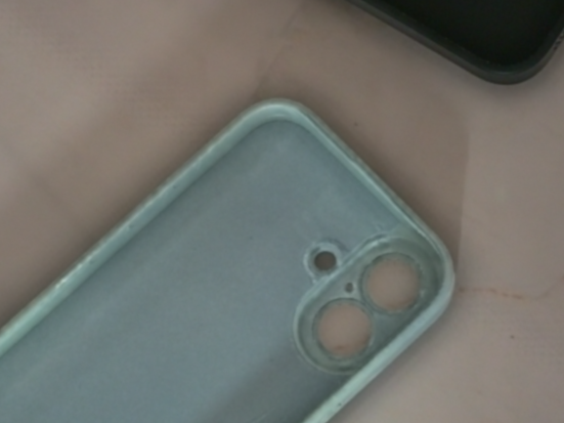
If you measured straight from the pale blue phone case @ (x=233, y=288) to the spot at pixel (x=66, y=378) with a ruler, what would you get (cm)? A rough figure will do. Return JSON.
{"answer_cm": 5}

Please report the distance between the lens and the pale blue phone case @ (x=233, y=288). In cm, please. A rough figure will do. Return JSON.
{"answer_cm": 75}

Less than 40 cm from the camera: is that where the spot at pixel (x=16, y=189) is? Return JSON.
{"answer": false}

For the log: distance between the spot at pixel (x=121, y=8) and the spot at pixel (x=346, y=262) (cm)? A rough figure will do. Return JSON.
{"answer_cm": 10}

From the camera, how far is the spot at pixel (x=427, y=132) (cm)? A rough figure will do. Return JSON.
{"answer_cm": 77}

